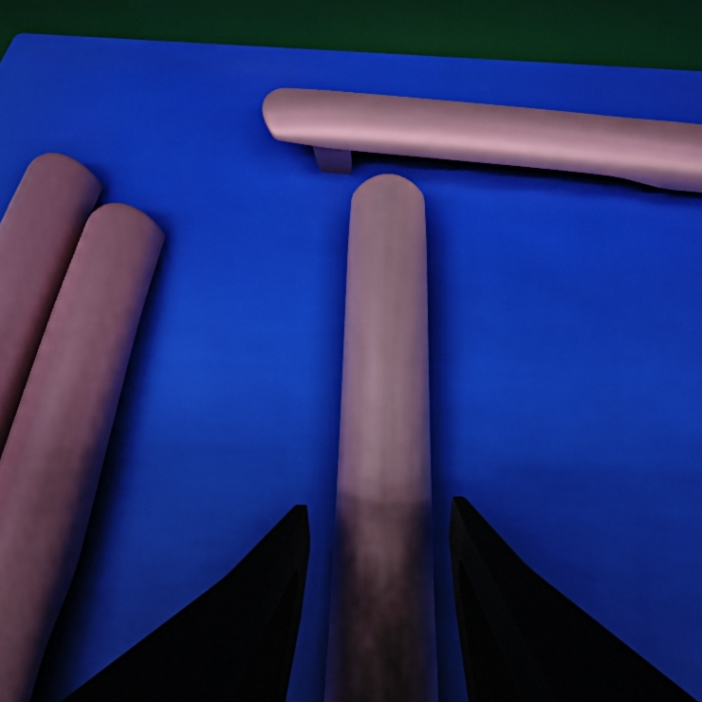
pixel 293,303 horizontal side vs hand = Left
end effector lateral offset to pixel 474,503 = 29 mm right
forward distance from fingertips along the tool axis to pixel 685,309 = 61 mm
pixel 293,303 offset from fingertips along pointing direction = 65 mm
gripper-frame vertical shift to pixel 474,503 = 10 mm down
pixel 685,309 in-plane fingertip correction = 107 mm right, 37 mm up
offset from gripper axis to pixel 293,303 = 32 mm left, 38 mm up
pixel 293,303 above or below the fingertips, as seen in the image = Above
